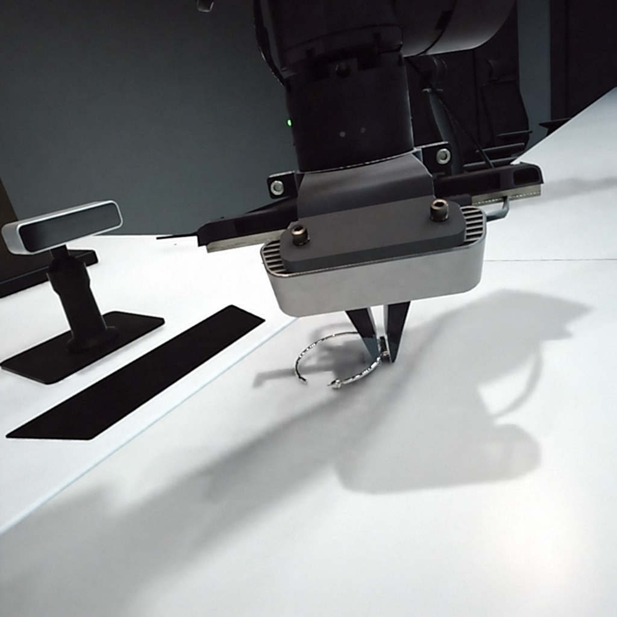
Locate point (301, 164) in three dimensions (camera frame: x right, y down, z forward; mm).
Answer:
(-3, -69, 217)

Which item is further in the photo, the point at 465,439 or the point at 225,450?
the point at 225,450

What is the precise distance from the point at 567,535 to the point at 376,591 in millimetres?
62

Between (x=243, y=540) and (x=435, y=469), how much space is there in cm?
7.7

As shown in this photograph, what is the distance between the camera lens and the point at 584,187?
1.885 feet

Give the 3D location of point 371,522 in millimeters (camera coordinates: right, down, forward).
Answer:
(22, 75, 160)

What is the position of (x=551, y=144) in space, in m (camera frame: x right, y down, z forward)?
(0.551, -0.371, 1.035)

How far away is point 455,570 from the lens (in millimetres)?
138

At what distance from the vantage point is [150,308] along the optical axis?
0.450m

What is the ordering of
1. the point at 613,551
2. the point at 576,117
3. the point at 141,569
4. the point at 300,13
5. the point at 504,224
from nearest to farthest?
the point at 613,551
the point at 141,569
the point at 300,13
the point at 504,224
the point at 576,117

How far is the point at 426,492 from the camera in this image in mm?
168

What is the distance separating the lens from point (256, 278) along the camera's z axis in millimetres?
483

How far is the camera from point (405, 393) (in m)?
0.230

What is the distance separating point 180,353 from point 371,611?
243mm

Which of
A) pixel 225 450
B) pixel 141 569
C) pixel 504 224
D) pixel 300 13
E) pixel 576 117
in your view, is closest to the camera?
pixel 141 569

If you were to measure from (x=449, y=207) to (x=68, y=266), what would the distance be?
0.302 metres

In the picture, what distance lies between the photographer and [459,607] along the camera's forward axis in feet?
0.418

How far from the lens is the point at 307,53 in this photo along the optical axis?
19.0 centimetres

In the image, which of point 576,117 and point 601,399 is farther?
point 576,117

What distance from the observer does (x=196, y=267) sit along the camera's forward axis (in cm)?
56.6

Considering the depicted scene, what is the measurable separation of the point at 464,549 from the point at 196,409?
160mm

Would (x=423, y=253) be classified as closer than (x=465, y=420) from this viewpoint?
Yes

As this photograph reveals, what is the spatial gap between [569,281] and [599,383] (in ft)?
0.437
